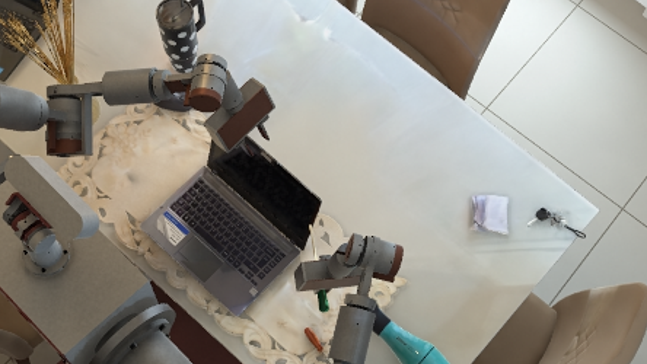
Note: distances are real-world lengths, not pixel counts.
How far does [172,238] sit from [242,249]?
17.6 centimetres

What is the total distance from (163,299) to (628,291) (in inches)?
51.97

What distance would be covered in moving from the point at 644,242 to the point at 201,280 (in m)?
1.683

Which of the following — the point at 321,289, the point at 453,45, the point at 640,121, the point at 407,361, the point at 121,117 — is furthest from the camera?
the point at 640,121

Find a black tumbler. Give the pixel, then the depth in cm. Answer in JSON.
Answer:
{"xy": [187, 41], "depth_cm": 252.1}

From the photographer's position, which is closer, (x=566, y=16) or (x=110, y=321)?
(x=110, y=321)

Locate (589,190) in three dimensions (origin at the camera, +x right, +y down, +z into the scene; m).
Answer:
(0.940, 0.029, 3.427)

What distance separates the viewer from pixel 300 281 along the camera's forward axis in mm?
2096

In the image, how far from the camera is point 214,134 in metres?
2.127

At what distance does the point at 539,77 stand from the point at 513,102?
15.2 centimetres

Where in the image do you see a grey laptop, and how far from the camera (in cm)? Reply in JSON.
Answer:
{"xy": [204, 227], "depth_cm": 248.9}

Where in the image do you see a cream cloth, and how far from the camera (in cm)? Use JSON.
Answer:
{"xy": [165, 150], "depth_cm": 258.6}

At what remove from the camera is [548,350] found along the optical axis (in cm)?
267.6

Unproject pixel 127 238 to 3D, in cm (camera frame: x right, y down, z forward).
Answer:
(-48.7, 13.9, 248.8)

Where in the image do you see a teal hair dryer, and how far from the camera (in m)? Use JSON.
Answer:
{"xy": [420, 358], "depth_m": 2.302}

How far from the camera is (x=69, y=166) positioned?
2559 mm

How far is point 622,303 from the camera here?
2.364 meters

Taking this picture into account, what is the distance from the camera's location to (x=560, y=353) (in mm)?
2548

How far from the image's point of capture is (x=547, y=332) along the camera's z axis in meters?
2.720

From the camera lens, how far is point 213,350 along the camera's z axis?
2.840 meters

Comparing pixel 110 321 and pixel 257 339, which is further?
pixel 257 339
